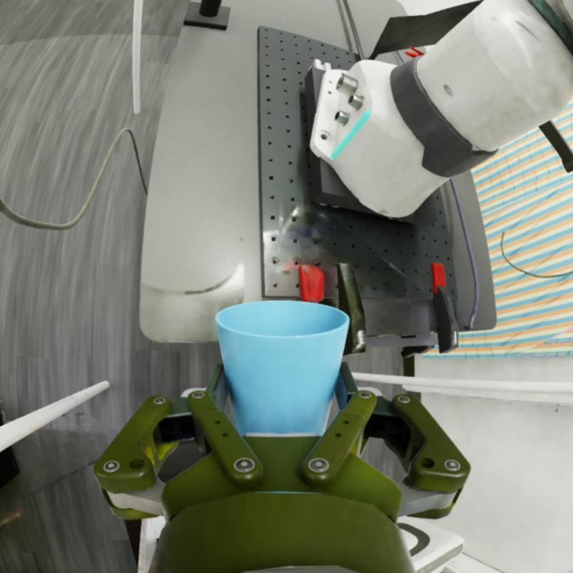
Prompt: What's the z-distance of the surface at (164, 300) from the camera?
A. 15.0 centimeters
B. 29.9 centimeters
Response: B. 29.9 centimeters

Prompt: Please determine whether the blue cup at (270, 388) is closer to the camera than the surface at (190, 282).
A. No
B. Yes
Response: B. Yes

Prompt: Work out how far the surface at (193, 291) is from the camera's viewpoint.
A. 31.2 centimeters
B. 15.0 centimeters
Response: A. 31.2 centimeters

